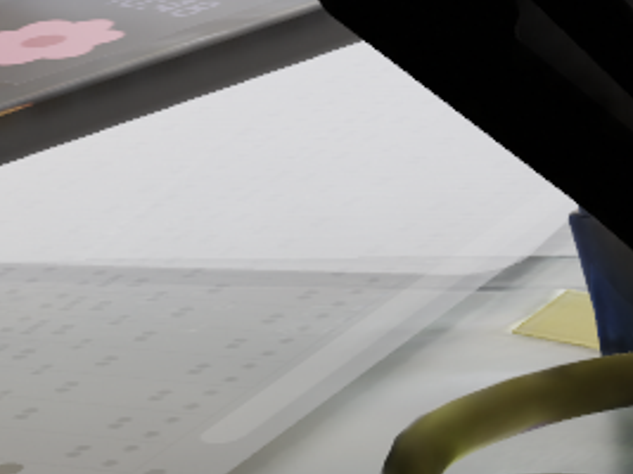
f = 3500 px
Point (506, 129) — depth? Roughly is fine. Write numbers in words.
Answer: thirty-three centimetres
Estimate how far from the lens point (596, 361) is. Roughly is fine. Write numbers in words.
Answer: forty-seven centimetres
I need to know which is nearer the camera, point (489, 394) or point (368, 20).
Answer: point (368, 20)
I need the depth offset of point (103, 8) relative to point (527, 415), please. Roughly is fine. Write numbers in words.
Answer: twenty-four centimetres
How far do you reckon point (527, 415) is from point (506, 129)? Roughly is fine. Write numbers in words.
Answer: fourteen centimetres
